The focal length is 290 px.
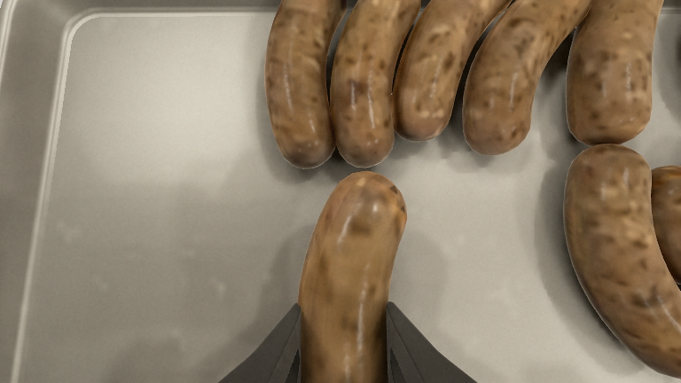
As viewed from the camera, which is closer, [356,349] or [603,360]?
[356,349]

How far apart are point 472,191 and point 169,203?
0.174m

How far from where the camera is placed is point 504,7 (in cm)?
16.0

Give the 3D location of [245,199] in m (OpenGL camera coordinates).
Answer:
(-0.055, -0.005, -0.167)

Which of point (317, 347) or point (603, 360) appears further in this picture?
point (603, 360)

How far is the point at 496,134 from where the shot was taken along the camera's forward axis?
0.142 metres

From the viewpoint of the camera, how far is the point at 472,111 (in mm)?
149

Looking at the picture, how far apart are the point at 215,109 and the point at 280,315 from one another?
126 mm

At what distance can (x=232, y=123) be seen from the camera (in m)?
0.173

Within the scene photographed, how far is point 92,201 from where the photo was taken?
0.552 feet

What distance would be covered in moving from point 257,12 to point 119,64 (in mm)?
92

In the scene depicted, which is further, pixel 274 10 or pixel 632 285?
pixel 274 10

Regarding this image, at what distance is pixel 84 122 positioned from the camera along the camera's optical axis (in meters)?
0.175

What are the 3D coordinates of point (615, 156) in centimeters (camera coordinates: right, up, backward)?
(13.2, 1.7, -13.8)

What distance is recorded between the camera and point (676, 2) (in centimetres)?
17.5

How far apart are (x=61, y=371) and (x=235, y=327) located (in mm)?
96

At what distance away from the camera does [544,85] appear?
17.3 cm
